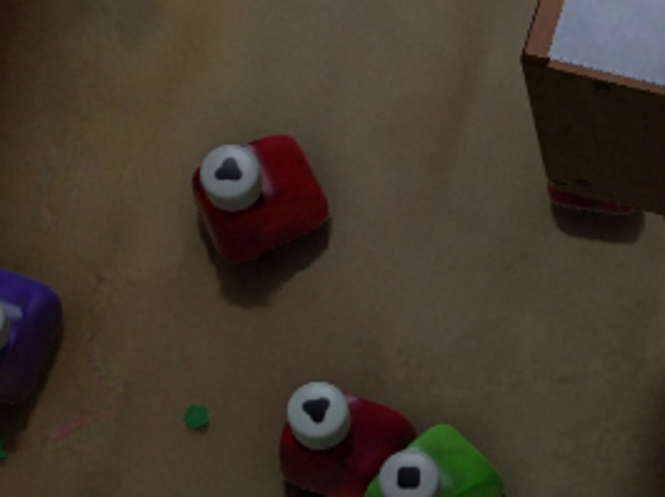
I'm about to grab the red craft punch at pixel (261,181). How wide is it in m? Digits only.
0.03
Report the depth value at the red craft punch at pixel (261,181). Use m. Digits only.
1.28
